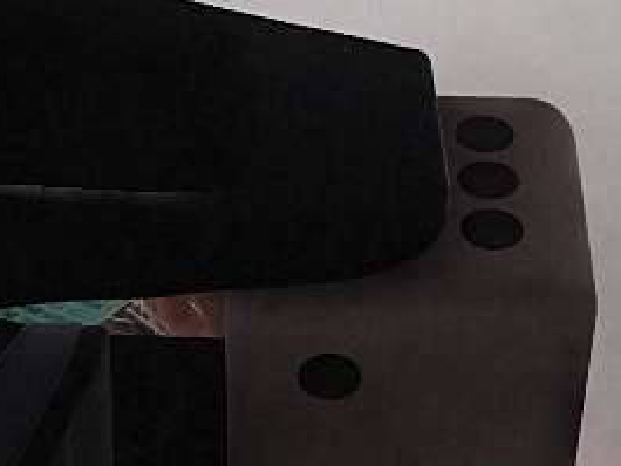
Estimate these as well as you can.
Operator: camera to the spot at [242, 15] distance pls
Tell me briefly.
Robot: 168 millimetres from the camera.
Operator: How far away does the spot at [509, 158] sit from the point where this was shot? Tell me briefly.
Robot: Roughly 167 millimetres.
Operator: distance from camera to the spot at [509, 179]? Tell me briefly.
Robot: Somewhere near 165 millimetres.
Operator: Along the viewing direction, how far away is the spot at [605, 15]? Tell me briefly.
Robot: Close to 344 millimetres.
